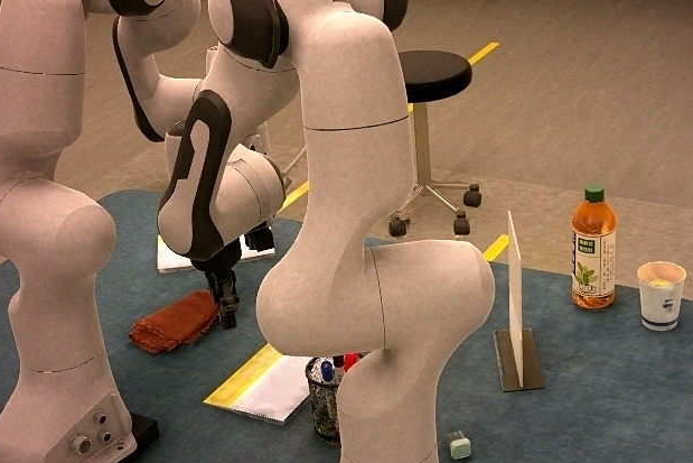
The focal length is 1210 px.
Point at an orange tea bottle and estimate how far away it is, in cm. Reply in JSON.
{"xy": [600, 261], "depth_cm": 187.3}
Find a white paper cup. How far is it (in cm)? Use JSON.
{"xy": [659, 308], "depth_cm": 182.7}
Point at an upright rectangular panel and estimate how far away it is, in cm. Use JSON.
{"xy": [514, 351], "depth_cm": 181.0}
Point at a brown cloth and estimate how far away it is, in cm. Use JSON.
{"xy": [169, 318], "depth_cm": 193.7}
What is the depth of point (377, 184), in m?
1.21
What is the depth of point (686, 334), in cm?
183.7
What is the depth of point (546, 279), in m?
2.01
